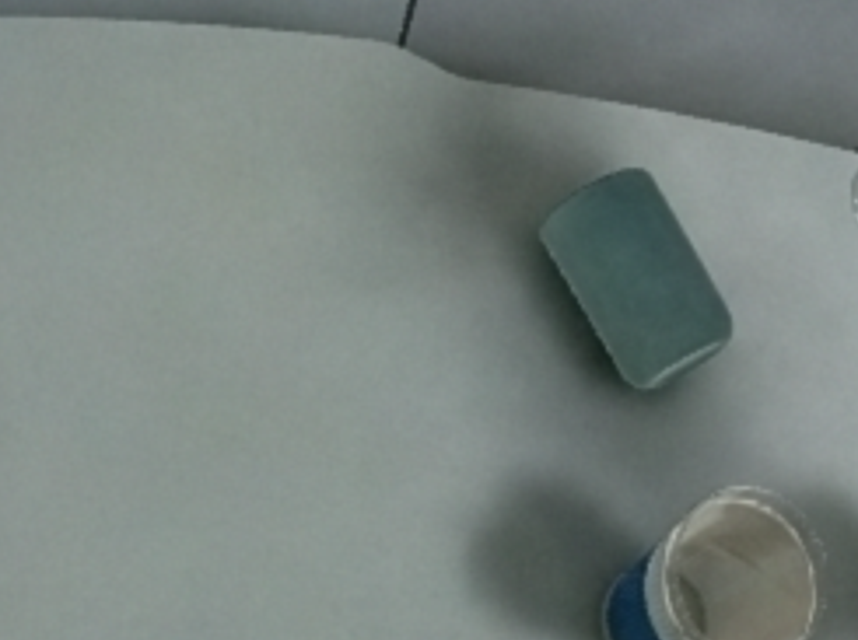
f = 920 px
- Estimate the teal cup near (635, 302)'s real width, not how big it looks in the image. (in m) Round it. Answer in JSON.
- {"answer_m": 0.07}
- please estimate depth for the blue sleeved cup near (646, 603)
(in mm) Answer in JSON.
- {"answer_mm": 374}
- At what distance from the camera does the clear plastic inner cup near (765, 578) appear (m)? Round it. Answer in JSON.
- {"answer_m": 0.39}
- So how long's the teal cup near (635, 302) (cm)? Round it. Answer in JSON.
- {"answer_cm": 11}
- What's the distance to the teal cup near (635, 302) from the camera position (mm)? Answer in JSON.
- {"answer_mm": 447}
